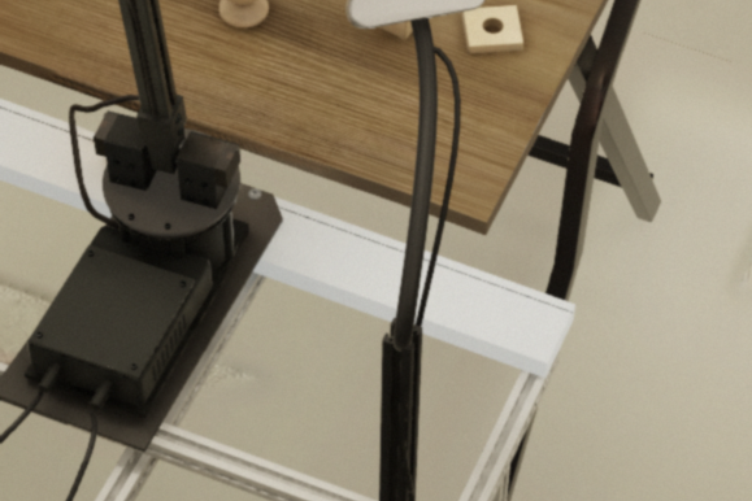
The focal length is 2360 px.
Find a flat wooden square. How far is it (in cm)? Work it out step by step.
Location: (509, 36)
Edge pixels: (464, 32), (520, 27)
Size in the image = sqrt((520 - 464)^2 + (32 - 27)^2) = 56 px
Real size ≈ 4.7 cm
Depth = focal length * real size / size in the image = 2360 * 4.7 / 56 = 198.1 cm
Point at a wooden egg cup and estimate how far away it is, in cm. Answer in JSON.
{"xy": [234, 7], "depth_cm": 194.9}
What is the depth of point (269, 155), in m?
1.883
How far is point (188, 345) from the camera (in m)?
1.755
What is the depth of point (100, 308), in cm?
171.0
